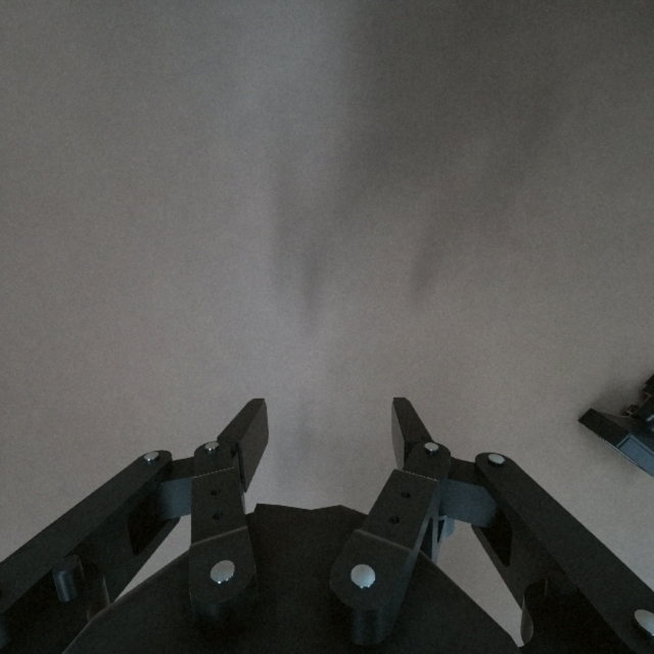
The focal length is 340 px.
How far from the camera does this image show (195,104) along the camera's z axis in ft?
0.610

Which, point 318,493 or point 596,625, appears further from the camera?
point 318,493

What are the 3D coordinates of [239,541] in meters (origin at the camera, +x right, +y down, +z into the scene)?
(-0.018, 0.045, 0.070)

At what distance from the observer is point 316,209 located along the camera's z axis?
20.0 cm

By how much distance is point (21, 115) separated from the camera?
0.630ft

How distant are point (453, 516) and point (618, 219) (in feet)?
0.645

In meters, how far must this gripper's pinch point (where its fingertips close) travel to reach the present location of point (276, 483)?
0.135

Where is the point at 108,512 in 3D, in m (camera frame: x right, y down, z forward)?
(-0.058, 0.050, 0.090)

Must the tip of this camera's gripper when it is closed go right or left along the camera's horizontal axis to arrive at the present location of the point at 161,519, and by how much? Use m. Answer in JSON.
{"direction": "left", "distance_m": 0.056}

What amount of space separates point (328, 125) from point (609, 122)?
150mm

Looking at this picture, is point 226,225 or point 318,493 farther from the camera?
point 318,493

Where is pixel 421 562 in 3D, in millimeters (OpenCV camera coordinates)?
(21, 51, 74)

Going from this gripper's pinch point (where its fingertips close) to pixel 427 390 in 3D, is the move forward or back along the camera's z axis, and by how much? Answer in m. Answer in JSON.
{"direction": "forward", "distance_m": 0.068}

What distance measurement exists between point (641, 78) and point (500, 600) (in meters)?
0.386

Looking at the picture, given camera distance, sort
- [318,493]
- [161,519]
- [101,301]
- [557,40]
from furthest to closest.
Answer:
[318,493], [101,301], [557,40], [161,519]

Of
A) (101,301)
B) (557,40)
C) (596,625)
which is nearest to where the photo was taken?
(596,625)

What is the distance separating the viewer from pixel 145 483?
0.102 meters

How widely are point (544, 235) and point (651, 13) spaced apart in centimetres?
10.9

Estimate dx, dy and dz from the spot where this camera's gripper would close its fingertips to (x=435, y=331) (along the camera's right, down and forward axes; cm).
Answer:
(7.0, -4.0, 5.4)

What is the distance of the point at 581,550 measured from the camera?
0.241 ft

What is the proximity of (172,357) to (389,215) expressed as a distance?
17.3 centimetres

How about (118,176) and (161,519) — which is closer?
(161,519)

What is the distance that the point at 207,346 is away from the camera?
23.1 centimetres

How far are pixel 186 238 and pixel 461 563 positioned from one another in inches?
13.04

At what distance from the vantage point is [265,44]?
0.576 feet

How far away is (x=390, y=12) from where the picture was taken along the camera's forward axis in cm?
16.9

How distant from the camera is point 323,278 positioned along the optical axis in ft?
0.698
